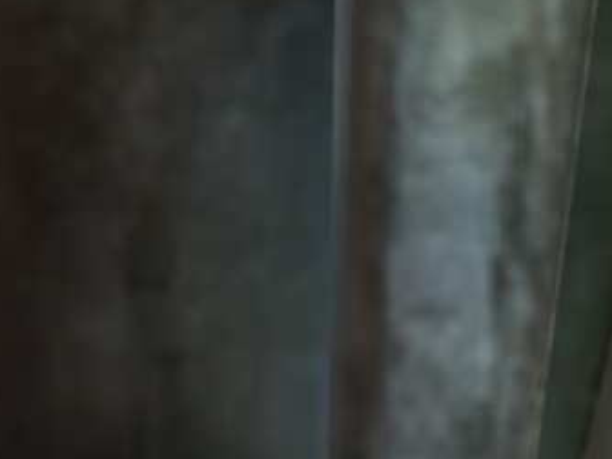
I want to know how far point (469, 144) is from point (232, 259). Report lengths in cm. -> 5
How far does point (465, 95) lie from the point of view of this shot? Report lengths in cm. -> 7
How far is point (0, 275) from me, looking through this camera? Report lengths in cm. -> 12
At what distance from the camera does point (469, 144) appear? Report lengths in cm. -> 7
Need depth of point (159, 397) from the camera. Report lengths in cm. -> 13
